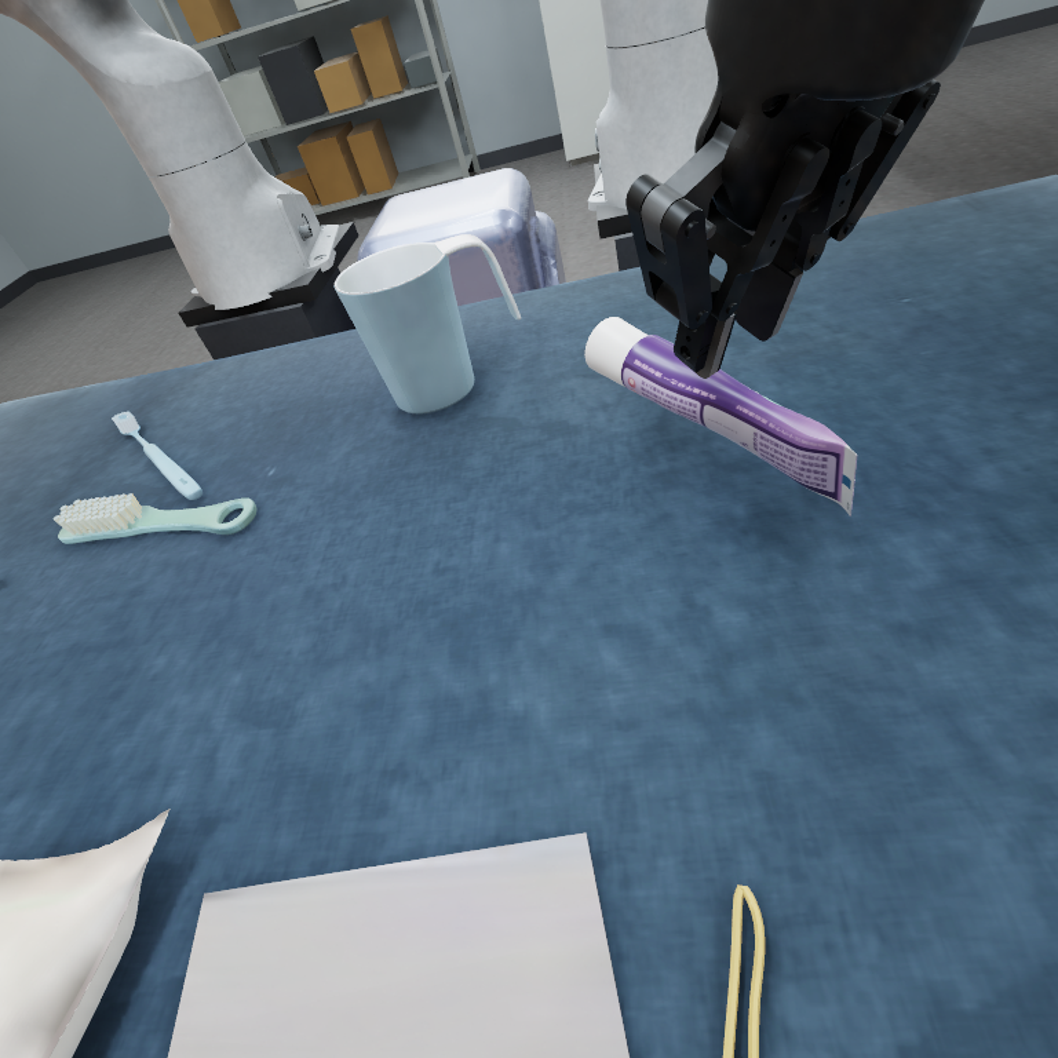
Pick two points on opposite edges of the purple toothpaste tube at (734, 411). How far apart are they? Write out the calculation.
True span: about 13.5 cm
Endpoints: (628, 351), (855, 481)
Span in pixels = sqrt((855 - 628)^2 + (481 - 351)^2) = 262 px
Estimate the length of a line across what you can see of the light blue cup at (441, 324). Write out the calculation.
True span: about 11.3 cm
Endpoints: (400, 245), (473, 383)
Span in pixels = sqrt((473 - 400)^2 + (383 - 245)^2) = 156 px
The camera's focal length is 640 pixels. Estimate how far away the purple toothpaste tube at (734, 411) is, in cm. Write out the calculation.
Distance from the camera = focal length * true span / span in pixels = 640 * 13.5 / 262 = 33.0 cm
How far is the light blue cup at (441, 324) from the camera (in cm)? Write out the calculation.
Distance from the camera = focal length * true span / span in pixels = 640 * 11.3 / 156 = 46.4 cm
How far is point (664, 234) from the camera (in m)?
0.206
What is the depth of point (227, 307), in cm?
74.4
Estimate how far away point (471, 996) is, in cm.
21.1
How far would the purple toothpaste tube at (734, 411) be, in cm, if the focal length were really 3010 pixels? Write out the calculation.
Distance from the camera = focal length * true span / span in pixels = 3010 * 13.5 / 262 = 155.1 cm
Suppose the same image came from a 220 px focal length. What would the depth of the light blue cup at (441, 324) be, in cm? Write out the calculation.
Distance from the camera = focal length * true span / span in pixels = 220 * 11.3 / 156 = 15.9 cm
